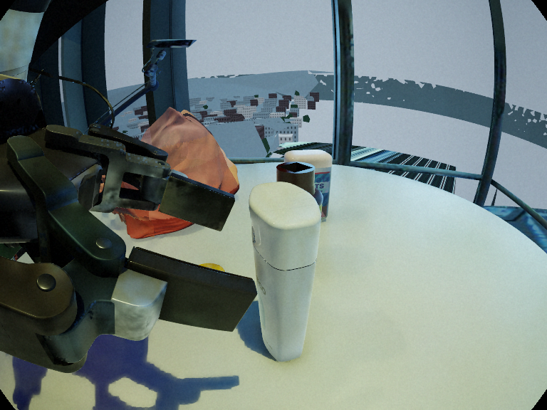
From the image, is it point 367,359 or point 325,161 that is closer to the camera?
point 367,359

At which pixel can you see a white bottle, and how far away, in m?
(283, 342), 0.120 m

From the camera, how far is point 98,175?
3.00 inches

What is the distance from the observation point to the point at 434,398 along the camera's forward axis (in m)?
0.088

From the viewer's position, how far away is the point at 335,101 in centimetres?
103.3

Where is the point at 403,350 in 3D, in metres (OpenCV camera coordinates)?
(0.101, 0.113, 0.131)

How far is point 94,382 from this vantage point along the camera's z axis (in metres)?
0.097

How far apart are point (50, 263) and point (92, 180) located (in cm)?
5.5

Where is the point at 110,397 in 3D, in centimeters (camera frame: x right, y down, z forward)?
(-11.8, 14.0, 9.1)

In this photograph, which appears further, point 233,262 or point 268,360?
point 233,262

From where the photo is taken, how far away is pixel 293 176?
177 millimetres

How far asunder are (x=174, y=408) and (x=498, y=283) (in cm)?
34.2

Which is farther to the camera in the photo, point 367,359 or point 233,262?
point 233,262

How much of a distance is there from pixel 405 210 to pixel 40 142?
0.423 metres

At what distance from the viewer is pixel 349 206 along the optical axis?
35.1cm

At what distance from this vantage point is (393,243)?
0.256 meters

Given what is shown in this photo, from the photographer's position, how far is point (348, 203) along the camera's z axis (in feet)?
1.174

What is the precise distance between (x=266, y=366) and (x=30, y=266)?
0.156 meters
